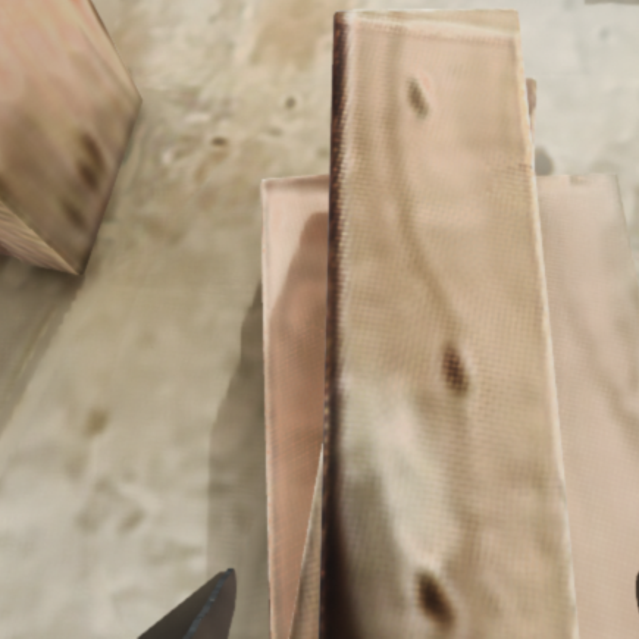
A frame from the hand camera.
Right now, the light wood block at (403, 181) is 8 cm from the gripper tips.
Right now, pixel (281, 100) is 20 cm from the gripper tips.
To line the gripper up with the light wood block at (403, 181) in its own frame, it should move 1 cm to the left and 7 cm up.
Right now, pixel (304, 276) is 10 cm from the gripper tips.
